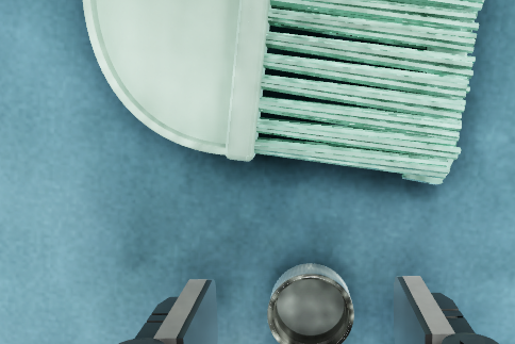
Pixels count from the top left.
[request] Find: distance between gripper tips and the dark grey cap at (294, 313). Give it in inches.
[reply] 0.7
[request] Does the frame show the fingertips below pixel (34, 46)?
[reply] yes
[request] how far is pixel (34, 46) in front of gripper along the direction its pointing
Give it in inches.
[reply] 0.8
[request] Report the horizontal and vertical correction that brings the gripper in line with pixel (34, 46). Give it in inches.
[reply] left: 3.2; up: 3.0
